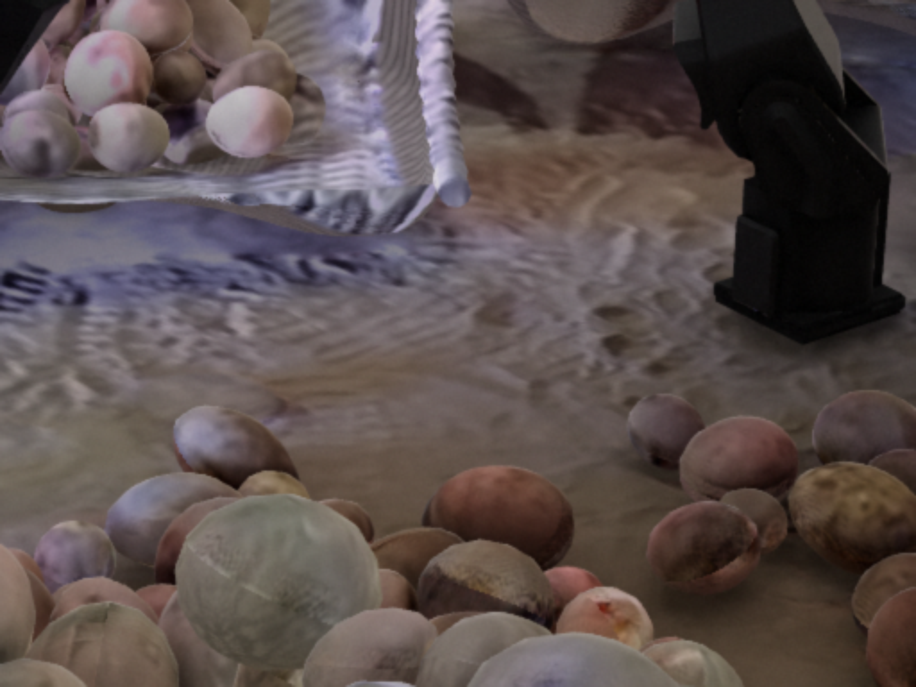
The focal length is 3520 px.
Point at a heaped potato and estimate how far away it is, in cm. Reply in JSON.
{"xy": [283, 585], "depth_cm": 104.0}
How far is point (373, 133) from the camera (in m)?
1.802
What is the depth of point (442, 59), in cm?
170.8
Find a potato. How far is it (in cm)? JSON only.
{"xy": [721, 542], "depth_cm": 134.0}
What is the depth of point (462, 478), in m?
1.369
